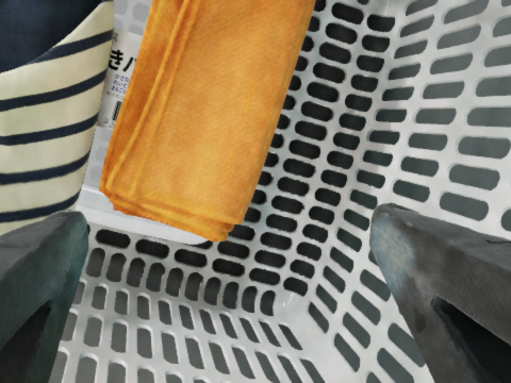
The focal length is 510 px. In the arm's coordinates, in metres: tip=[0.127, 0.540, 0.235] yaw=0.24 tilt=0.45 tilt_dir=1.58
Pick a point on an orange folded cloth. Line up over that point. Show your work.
Orange folded cloth: pixel (160, 166)
Going straight down, the gripper lands at: (179, 166)
Offset right in the picture ~ -0.009 m
Offset up in the picture ~ -0.001 m
Picture right, in the arm's axes = (cos(yaw), sin(yaw)) = (cos(0.24), sin(0.24)) = (0.971, 0.238)
Picture up, in the arm's axes = (-sin(yaw), cos(yaw)) = (-0.238, 0.971)
Move = offset right * picture right + offset up * picture up = -0.009 * (0.971, 0.238) + (-0.001) * (-0.238, 0.971) = (-0.009, -0.003) m
Goal = tip + move = (0.127, 0.540) + (-0.009, -0.003) = (0.118, 0.537) m
Length of the move = sqrt((-0.009)**2 + (-0.003)**2) = 0.009 m
Lined up before the move (within 0.02 m)? 0.009 < 0.02, so yes
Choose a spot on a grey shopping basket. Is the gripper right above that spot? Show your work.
Grey shopping basket: pixel (283, 307)
Going straight down, the gripper lands at: (179, 166)
Offset right in the picture ~ 0.088 m
Offset up in the picture ~ -0.119 m
Picture right, in the arm's axes = (cos(yaw), sin(yaw)) = (cos(0.24), sin(0.24)) = (0.971, 0.238)
Picture up, in the arm's axes = (-sin(yaw), cos(yaw)) = (-0.238, 0.971)
Move = offset right * picture right + offset up * picture up = 0.088 * (0.971, 0.238) + (-0.119) * (-0.238, 0.971) = (0.114, -0.095) m
Goal = tip + move = (0.127, 0.540) + (0.114, -0.095) = (0.241, 0.445) m
Length of the move = sqrt(0.114**2 + (-0.095)**2) = 0.148 m
Lined up (within 0.02 m)? 0.148 >= 0.02, so no
